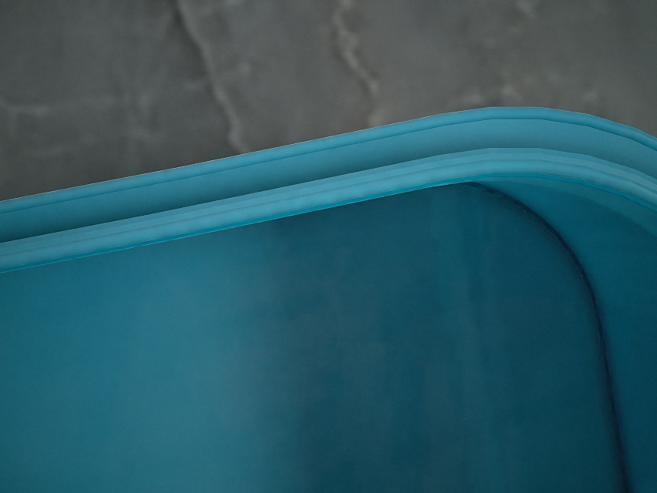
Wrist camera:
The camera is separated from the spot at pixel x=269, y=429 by 109 millimeters.
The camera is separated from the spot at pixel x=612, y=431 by 108 millimeters.
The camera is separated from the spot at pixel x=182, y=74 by 112 millimeters.
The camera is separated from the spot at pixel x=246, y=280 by 109 millimeters.
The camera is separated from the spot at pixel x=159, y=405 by 109 millimeters.
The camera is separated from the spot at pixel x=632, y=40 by 111 millimeters.
